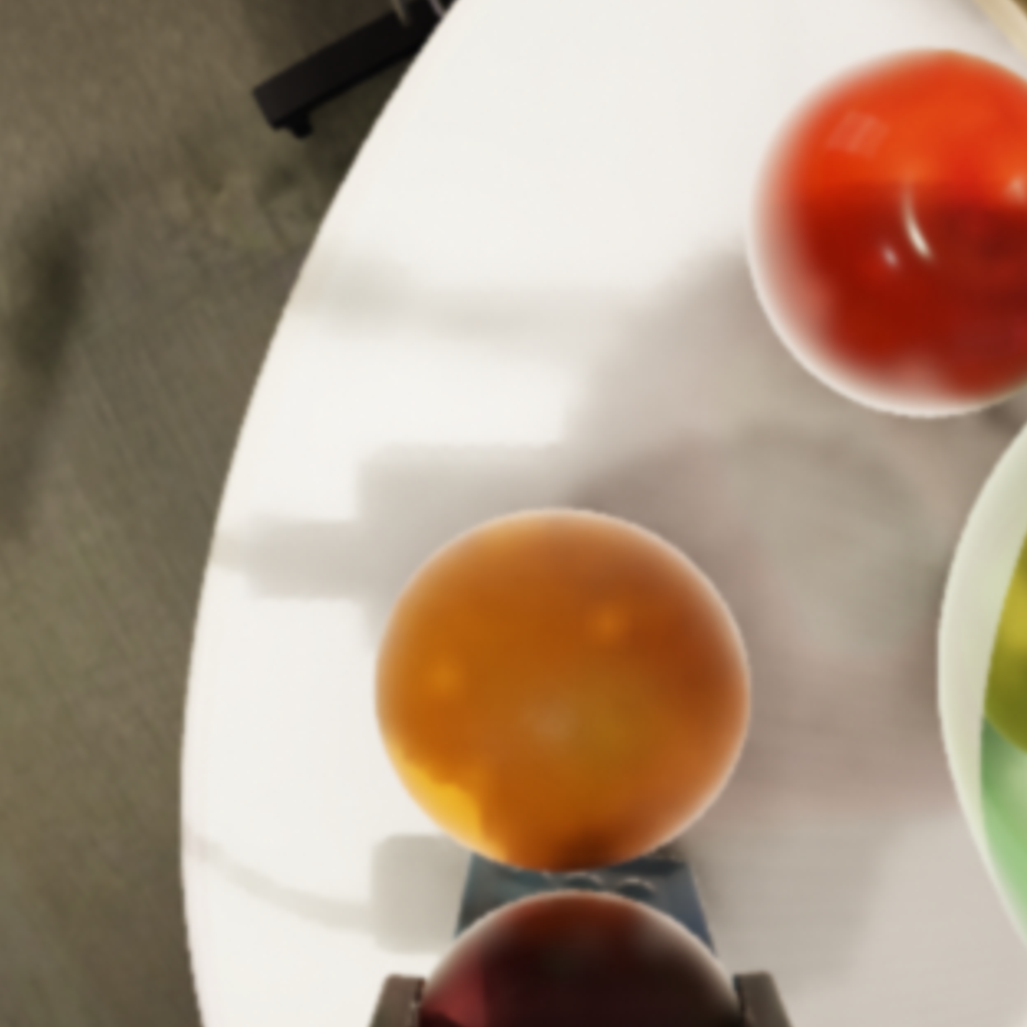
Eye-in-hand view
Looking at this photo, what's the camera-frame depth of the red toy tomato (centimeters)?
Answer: 15.6
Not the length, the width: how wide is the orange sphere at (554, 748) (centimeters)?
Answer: 6.8
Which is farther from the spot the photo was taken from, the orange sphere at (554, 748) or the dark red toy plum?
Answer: orange sphere
